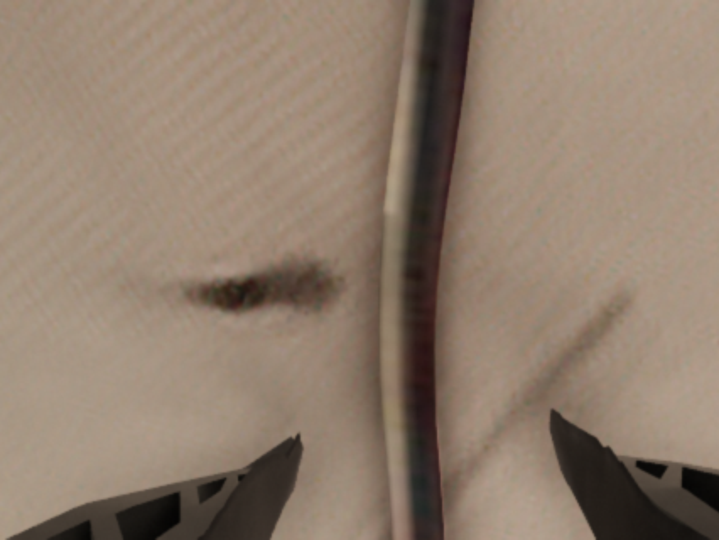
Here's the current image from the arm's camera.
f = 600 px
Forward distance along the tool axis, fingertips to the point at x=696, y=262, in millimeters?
~7 mm
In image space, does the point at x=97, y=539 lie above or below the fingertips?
below
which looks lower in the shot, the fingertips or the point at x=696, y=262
the fingertips
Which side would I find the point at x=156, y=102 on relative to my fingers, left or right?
left
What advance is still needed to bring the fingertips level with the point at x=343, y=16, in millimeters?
~7 mm
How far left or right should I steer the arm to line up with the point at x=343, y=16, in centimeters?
1.6 cm to the left
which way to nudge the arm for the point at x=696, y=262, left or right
right
